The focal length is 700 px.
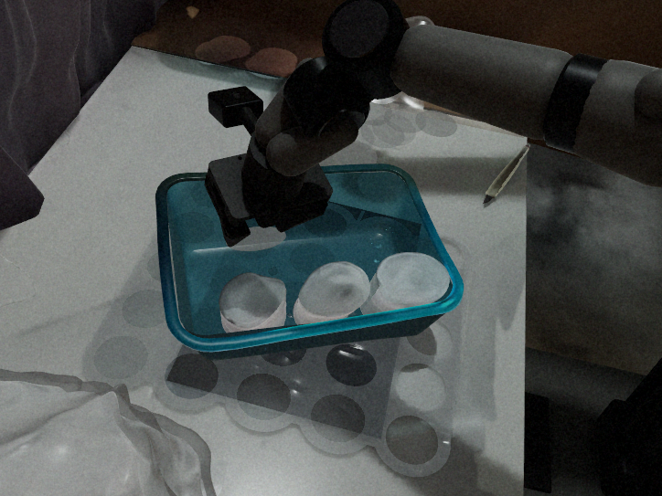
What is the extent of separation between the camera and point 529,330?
1.740 meters

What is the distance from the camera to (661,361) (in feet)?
3.741

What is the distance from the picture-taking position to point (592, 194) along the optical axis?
214.4cm

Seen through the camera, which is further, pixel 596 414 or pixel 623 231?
pixel 623 231

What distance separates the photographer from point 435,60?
486 mm

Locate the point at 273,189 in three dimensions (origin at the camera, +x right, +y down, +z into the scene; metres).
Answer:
(-0.050, -0.051, 0.608)

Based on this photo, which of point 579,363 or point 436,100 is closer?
point 436,100

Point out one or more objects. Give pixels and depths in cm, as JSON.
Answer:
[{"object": "translucent plastic sheet", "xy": [286, 391], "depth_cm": 67.2}, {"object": "translucent disc", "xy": [406, 131], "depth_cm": 97.2}, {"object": "clear disc", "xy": [433, 119], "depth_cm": 101.8}]

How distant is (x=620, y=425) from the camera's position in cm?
125.8

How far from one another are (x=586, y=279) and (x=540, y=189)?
36.0 centimetres

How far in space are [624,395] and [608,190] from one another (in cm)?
93.8

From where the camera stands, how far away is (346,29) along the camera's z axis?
51.2cm

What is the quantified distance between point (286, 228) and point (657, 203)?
5.880ft

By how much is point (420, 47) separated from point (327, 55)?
7.1 cm

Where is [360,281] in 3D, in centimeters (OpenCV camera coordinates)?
(2.9, 3.4, 69.4)

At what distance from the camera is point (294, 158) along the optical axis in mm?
572

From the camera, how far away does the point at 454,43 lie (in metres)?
0.483

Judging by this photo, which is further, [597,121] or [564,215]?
[564,215]
